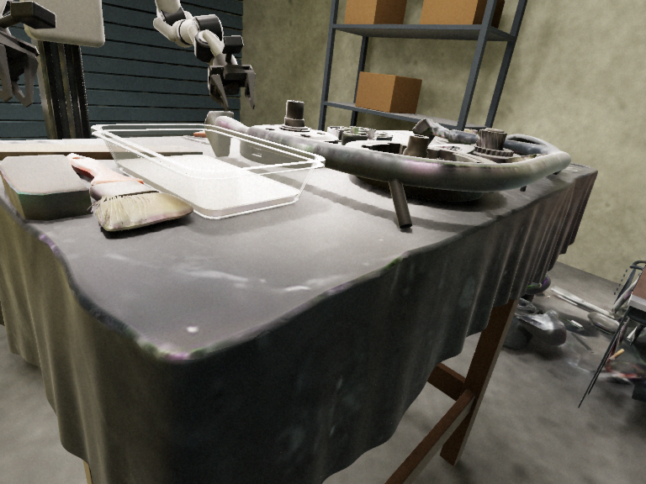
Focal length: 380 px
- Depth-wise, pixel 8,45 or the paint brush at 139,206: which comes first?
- the paint brush at 139,206
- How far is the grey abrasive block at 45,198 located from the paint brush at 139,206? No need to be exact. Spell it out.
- five centimetres
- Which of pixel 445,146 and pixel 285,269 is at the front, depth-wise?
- pixel 285,269
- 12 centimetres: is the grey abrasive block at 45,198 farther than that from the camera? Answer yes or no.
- yes
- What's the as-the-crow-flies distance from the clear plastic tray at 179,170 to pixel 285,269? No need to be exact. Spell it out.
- nine centimetres
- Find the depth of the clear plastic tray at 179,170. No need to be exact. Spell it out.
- twenty-three centimetres
